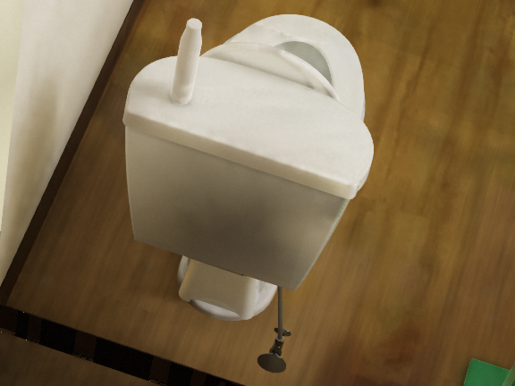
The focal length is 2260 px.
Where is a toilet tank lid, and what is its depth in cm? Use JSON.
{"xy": [300, 124], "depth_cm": 427.8}
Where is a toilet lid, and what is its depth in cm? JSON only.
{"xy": [267, 60], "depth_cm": 432.2}
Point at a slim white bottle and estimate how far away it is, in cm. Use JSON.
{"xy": [190, 50], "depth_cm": 414.4}
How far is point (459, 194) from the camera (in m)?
5.266
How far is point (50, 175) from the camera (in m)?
4.976
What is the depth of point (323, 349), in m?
4.939
